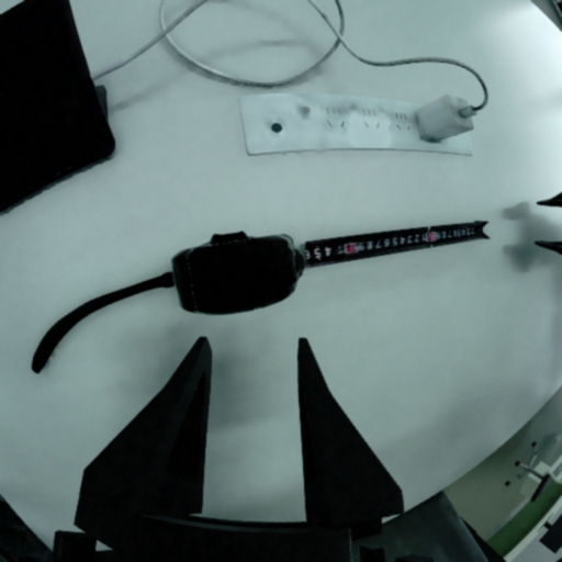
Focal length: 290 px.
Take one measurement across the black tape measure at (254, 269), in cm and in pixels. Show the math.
Actual span ≈ 8.6 cm
Opposite edges: (173, 281), (305, 262)
Apparent span = sqrt((305 - 173)^2 + (281 - 262)^2) = 133 px
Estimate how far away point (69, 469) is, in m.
0.217
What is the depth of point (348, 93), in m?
0.244
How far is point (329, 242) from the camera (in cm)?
24.2
